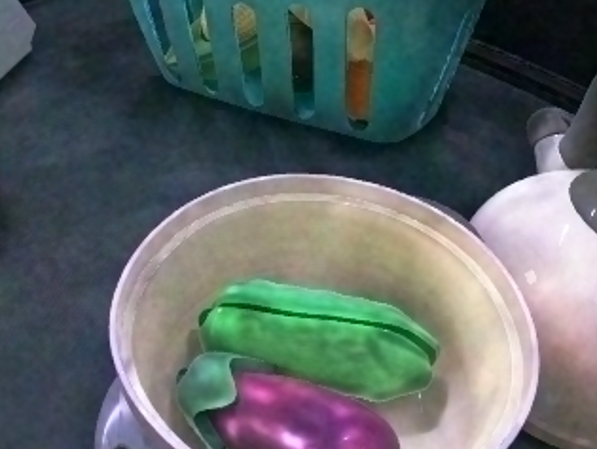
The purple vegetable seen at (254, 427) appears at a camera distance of 142 millimetres.
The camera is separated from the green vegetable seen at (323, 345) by 167 millimetres.
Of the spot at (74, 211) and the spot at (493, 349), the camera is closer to the spot at (493, 349).
